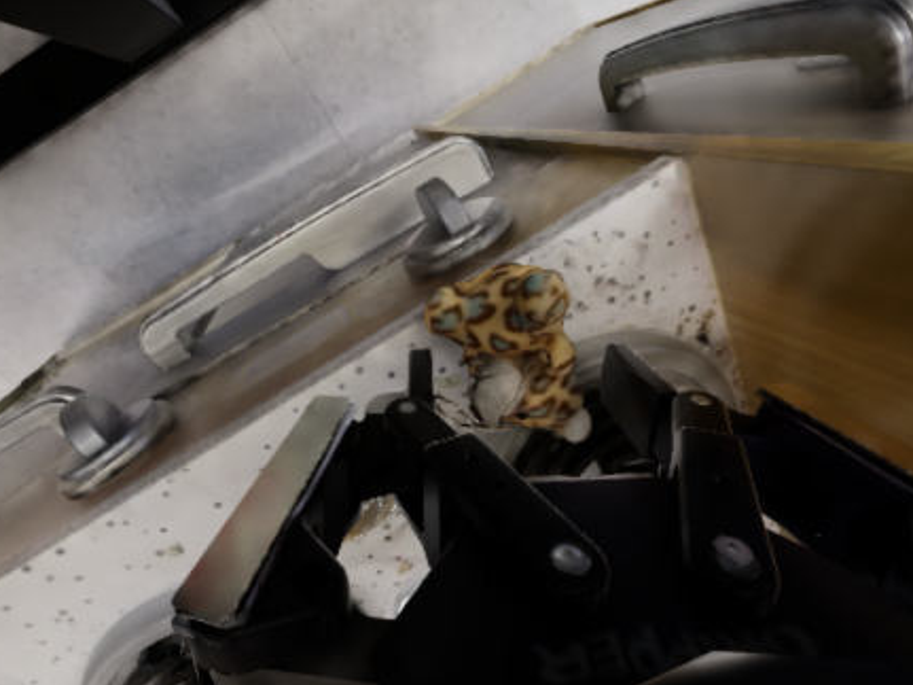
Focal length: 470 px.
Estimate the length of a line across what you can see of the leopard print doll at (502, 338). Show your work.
True size ≈ 6.0 cm
Edge pixels: (494, 265), (514, 428)
Apparent size = sqrt((514 - 494)^2 + (428 - 265)^2) = 164 px
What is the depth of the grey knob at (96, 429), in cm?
21.8
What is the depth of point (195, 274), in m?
0.67
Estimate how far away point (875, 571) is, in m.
0.10
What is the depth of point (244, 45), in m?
0.60
